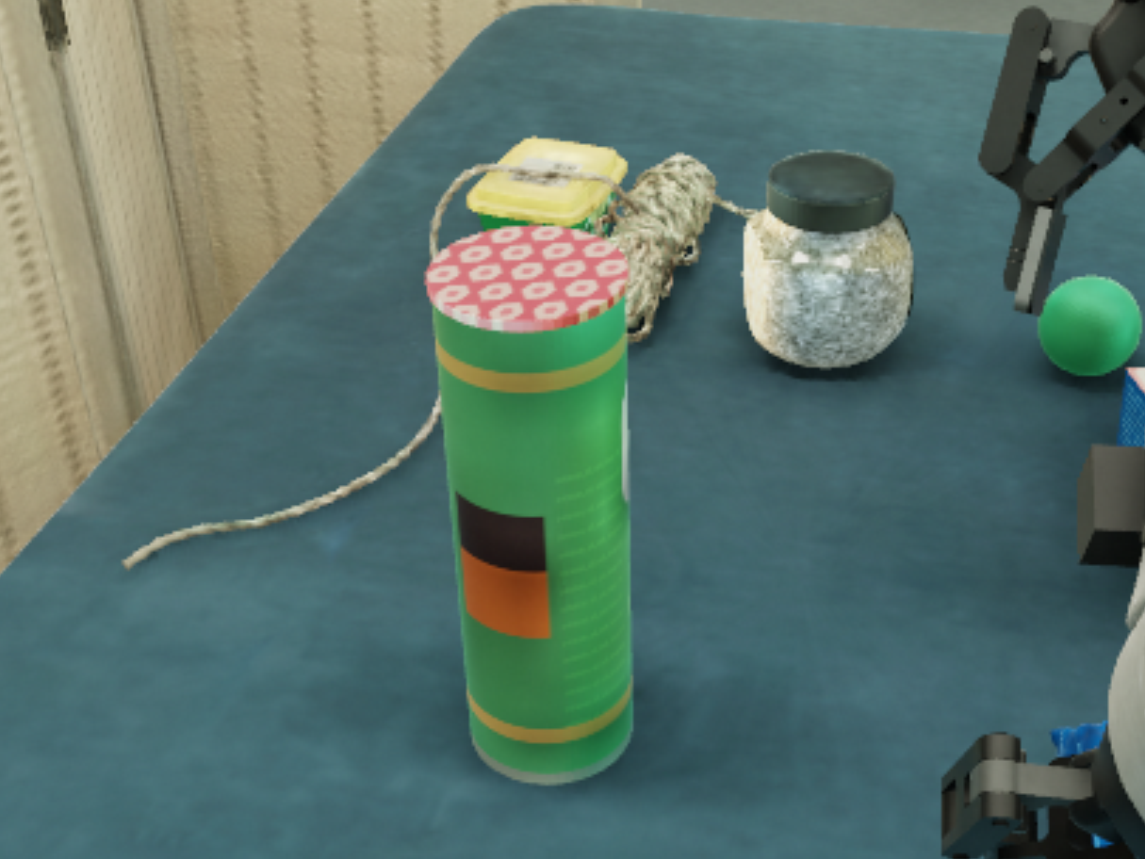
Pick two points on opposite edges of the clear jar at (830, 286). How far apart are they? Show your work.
Real size ≈ 9.1 cm
Edge pixels: (744, 286), (913, 286)
Apparent size = 913 - 744 = 169 px
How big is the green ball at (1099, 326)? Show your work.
Real size ≈ 5.1 cm
Edge pixels: (1038, 326), (1141, 326)
Apparent size = 1141 - 1038 = 103 px
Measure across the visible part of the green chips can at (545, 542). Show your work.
Real size ≈ 6.3 cm
Edge pixels: (455, 547), (630, 539)
Apparent size = √((630 - 455)² + (547 - 539)²) = 175 px
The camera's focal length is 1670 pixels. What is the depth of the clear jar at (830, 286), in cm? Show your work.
Depth = focal length · real size / apparent size = 1670 · 9.1 / 169 = 89.9 cm
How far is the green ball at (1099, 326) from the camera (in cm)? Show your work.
Depth = focal length · real size / apparent size = 1670 · 5.1 / 103 = 82.7 cm
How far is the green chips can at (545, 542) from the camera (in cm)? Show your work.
Depth = focal length · real size / apparent size = 1670 · 6.3 / 175 = 60.1 cm
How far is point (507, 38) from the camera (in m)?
1.303
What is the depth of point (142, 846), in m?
0.619
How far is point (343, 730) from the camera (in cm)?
66.8
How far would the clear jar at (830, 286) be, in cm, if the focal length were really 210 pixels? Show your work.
Depth = focal length · real size / apparent size = 210 · 9.1 / 169 = 11.3 cm
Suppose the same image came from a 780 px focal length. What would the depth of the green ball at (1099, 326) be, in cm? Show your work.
Depth = focal length · real size / apparent size = 780 · 5.1 / 103 = 38.6 cm
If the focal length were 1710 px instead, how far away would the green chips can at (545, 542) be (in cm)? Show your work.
Depth = focal length · real size / apparent size = 1710 · 6.3 / 175 = 61.6 cm
